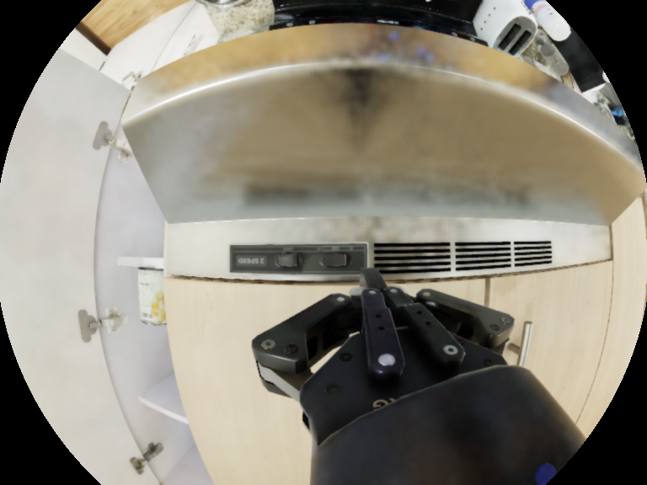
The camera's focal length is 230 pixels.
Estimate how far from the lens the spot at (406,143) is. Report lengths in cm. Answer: 13.1
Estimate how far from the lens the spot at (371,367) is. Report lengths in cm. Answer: 6.5
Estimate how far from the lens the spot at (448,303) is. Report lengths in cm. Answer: 10.3
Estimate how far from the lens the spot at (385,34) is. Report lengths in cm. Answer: 8.2
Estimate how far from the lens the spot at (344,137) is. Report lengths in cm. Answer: 13.0
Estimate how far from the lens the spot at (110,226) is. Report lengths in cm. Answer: 31.6
